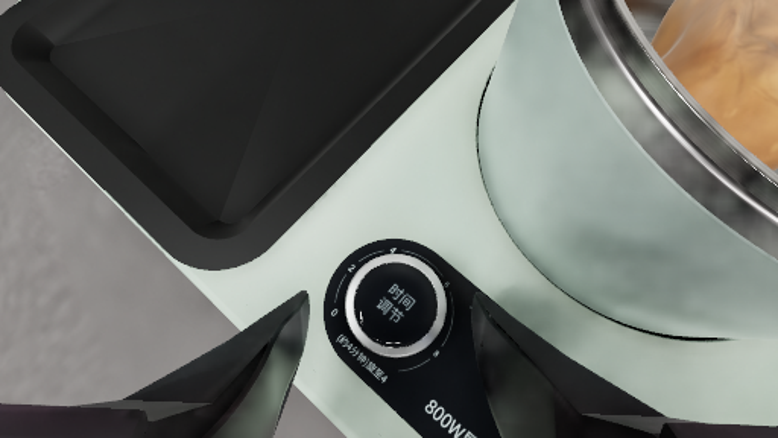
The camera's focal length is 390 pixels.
What side-to-side motion aligns the claw with the spot at pixel (335, 250) (millimeters)? left 21
Determine the axial distance between the fingertips and the spot at pixel (456, 134). (in millimeters) Digits only. 58
From the tips of the fingers, how far forward along the approach axis is the spot at pixel (335, 250) (millimeters)? Digits only. 27
From the tips of the fingers, how far forward along the approach axis is the spot at pixel (224, 244) (millimeters)? Digits only. 27
Left or right: where is the spot at pixel (224, 244) relative to the jaws? left
Left or right: which way must the jaws travel to line up with the spot at pixel (456, 134)? right
in gripper frame, up/down to the spot at pixel (335, 250) (millimeters)? up 8
